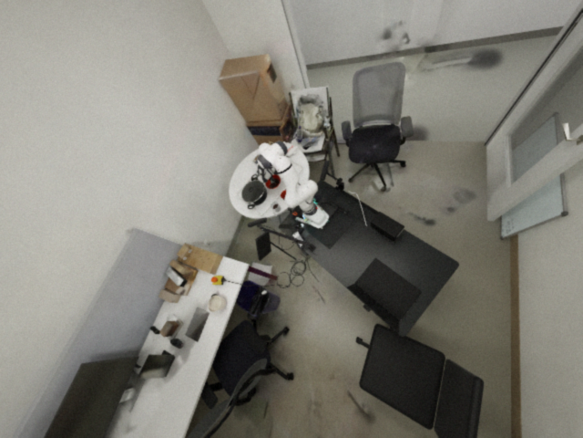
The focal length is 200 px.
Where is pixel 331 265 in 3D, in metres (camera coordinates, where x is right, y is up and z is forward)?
(0.304, -0.353, 1.539)

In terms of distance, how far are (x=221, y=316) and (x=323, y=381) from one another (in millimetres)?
1166

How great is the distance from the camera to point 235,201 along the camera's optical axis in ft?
6.945

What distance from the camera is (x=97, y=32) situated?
4.117 ft

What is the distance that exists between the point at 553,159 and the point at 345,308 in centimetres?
188.4

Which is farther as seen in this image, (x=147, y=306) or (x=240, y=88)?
(x=240, y=88)

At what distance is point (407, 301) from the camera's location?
1.284m

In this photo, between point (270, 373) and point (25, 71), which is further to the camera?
point (270, 373)

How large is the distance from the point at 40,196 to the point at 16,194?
8.3cm

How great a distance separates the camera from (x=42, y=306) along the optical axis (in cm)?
125.0

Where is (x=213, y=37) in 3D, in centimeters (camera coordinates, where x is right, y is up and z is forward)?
(-76.6, 177.9, 197.4)

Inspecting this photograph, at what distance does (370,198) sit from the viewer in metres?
2.438

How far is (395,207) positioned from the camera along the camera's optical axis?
7.539 feet

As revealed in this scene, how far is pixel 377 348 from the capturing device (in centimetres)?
148.0

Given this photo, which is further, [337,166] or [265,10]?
[337,166]

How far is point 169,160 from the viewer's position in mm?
1800

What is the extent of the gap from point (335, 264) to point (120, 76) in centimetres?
203.0
